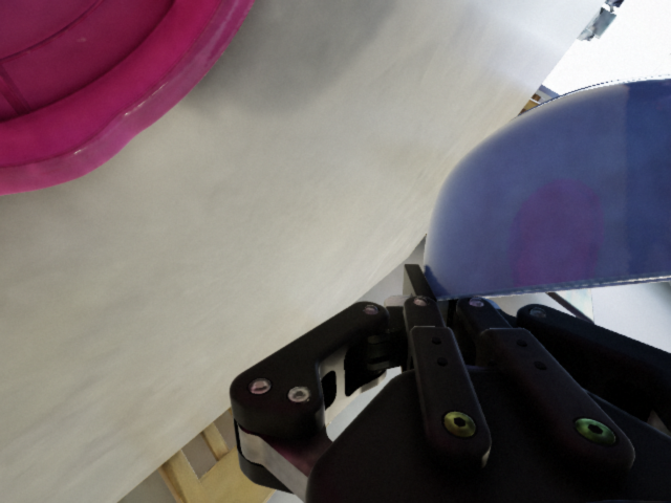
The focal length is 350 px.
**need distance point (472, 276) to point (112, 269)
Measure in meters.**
about 0.147 m

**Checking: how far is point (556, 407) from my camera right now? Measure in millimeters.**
about 71 mm

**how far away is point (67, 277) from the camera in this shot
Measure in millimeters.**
about 134 mm

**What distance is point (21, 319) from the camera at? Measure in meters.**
about 0.131 m

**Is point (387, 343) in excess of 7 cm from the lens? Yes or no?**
yes

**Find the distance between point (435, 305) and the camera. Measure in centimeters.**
about 11.9 cm

